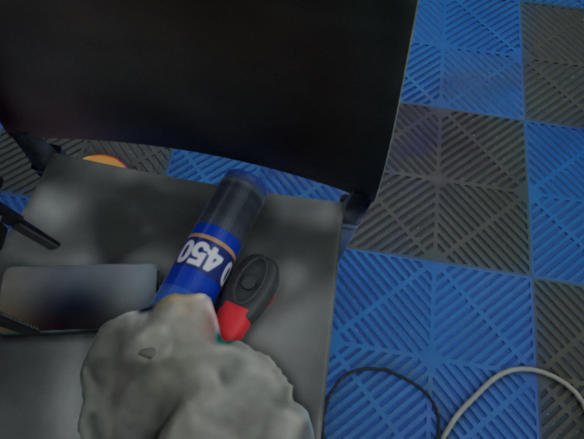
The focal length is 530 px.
Checking the point at [444, 411] against the point at [529, 67], the farther from the camera turns out to be the point at [529, 67].
The distance of the point at [511, 248] from the point at [242, 0] is about 86.5 cm.
From the camera's viewpoint, the farther of the point at [511, 248] and the point at [490, 36] is the point at [490, 36].
A string stretched from the point at [529, 67] to the point at [472, 327] would measure 70.5 cm.
Taking the point at [242, 0] as the reference, the point at [472, 327] is farther away by 57.2 cm.
